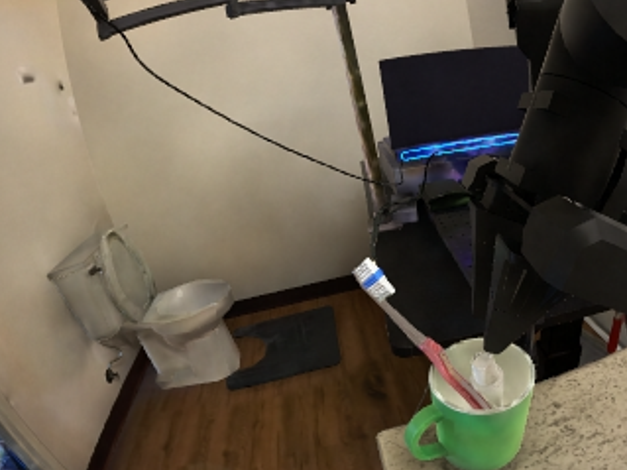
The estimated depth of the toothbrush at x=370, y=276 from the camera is 25 centimetres.
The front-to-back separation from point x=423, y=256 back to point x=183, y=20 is 97 centimetres.
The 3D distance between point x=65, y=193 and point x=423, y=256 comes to 173 centimetres.
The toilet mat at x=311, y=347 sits 179 centimetres from the camera.
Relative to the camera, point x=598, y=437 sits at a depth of 22 centimetres.
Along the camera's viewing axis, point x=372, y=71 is 178 centimetres out.
